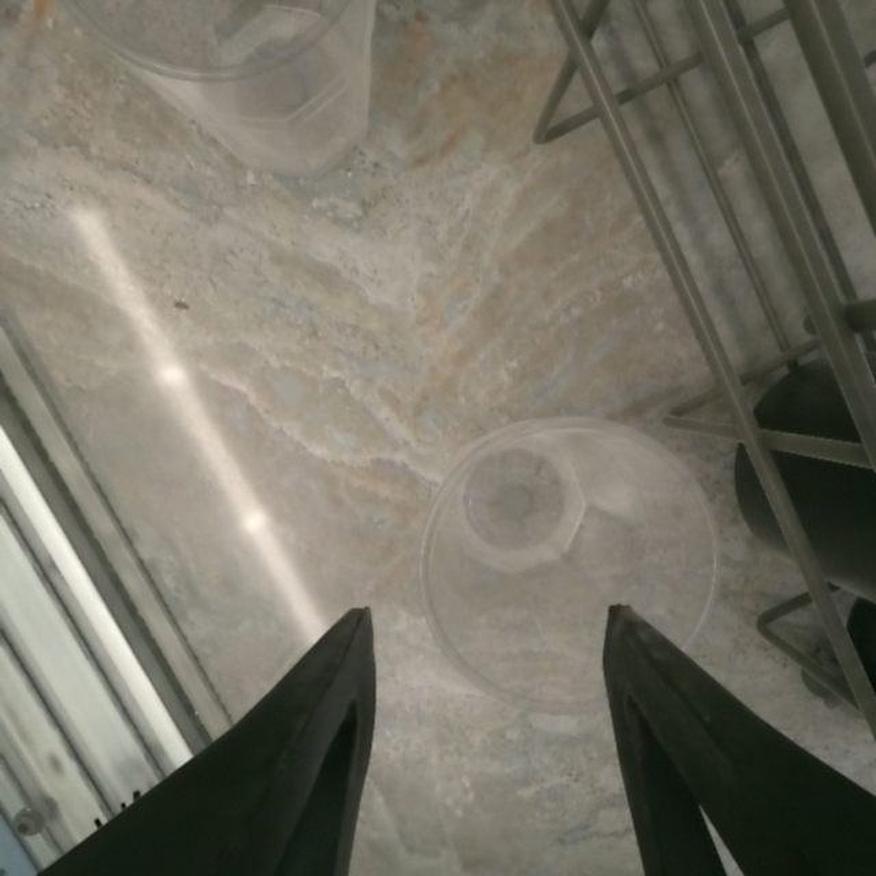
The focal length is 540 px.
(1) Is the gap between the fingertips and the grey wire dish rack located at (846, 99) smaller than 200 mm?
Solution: yes
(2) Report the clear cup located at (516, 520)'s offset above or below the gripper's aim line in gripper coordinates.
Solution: down: 55 mm
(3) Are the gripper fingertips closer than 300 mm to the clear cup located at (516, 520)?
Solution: yes
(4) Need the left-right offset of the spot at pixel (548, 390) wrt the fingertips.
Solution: right: 33 mm
